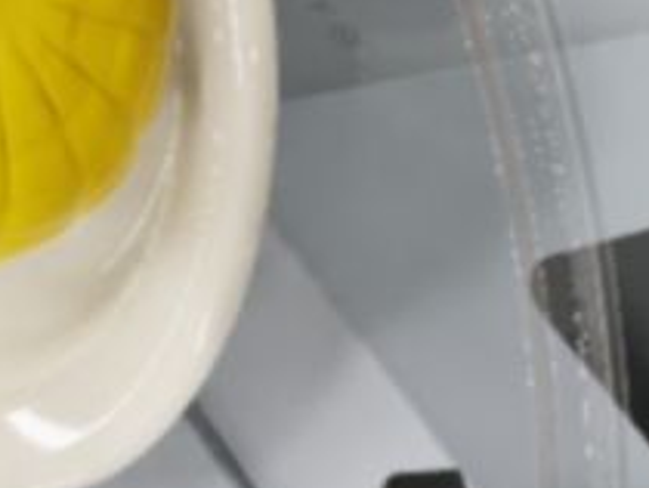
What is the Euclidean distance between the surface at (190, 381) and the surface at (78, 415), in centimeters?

2.5 cm

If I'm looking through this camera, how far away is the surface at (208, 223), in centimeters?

18.3 cm

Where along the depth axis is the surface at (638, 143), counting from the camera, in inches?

10.2 in

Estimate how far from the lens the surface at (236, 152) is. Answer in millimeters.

177 mm

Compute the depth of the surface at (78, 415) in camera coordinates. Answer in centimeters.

21.3 cm

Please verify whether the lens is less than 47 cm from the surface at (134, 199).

Yes

